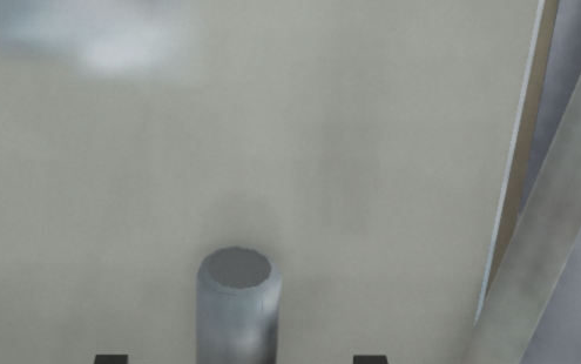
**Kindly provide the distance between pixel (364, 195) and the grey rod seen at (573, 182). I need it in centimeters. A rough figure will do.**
3

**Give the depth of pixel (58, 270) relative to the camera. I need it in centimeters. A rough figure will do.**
14

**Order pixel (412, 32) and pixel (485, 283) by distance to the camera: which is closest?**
pixel (412, 32)

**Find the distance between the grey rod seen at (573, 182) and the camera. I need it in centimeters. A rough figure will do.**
13

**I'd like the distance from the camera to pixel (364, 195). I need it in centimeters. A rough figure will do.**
14

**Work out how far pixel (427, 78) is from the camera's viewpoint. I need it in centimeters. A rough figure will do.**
13

